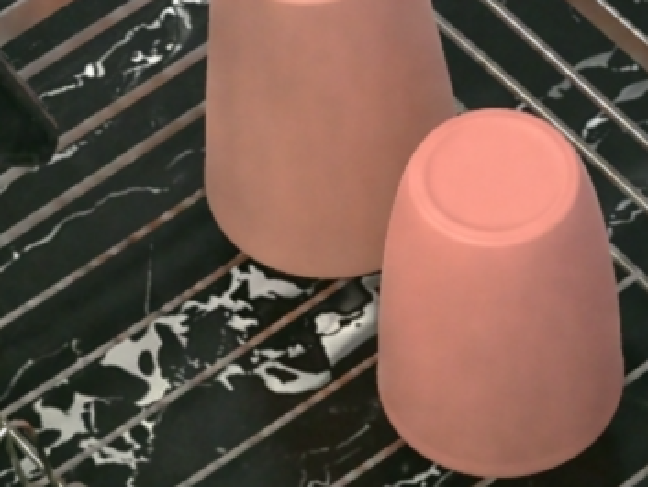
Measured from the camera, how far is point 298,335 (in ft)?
4.020

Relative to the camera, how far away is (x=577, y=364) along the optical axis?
3.683 feet

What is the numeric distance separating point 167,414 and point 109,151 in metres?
0.112

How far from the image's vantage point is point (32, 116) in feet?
3.384

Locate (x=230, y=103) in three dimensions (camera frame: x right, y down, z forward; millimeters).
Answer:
(-30, -44, 1160)

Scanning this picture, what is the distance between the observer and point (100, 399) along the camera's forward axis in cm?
121.5

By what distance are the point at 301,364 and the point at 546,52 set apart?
0.436 ft

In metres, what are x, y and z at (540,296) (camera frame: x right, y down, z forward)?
(0.064, 0.016, 1.092)

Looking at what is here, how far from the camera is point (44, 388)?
3.878ft

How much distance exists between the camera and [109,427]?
1208 mm

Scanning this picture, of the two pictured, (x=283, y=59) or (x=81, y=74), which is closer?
(x=283, y=59)

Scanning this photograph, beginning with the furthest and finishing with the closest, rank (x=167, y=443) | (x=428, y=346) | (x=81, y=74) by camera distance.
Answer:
(x=81, y=74) > (x=167, y=443) > (x=428, y=346)

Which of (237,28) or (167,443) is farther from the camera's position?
(167,443)

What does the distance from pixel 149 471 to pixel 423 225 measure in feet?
0.529

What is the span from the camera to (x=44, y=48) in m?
1.303

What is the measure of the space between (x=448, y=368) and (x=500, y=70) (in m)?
0.139

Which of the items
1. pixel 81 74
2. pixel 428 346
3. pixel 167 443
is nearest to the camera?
pixel 428 346

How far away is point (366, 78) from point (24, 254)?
0.565 ft

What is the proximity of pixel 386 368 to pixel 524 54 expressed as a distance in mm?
181

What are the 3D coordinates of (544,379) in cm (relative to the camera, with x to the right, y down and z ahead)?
(6.7, 4.1, 111.9)

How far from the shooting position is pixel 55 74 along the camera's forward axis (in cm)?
129.6

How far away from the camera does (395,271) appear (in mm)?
1111

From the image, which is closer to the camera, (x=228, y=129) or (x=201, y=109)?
(x=228, y=129)
